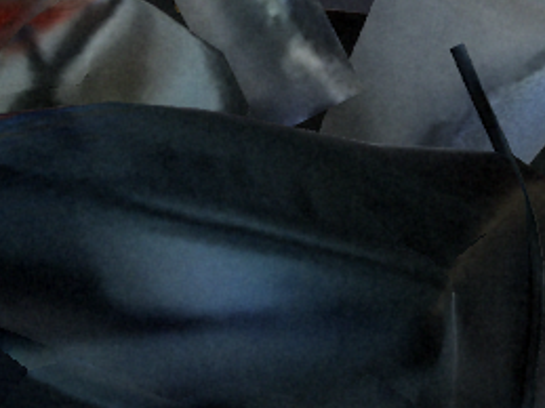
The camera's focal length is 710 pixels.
the point at x=186, y=388 range from camera ... 3.7 in
estimated 3D distance, the point at x=518, y=234 to the point at x=535, y=356 ... 1.1 in
measured depth of the point at x=17, y=51 ... 6.5 in
the point at x=438, y=223 depth ... 5.3 in
nearer of the point at x=360, y=392 and the point at x=518, y=234 ... The point at x=360, y=392
the point at x=535, y=356 distance from lens ... 6.5 in
distance from camera to the point at x=247, y=276 ... 4.0 in
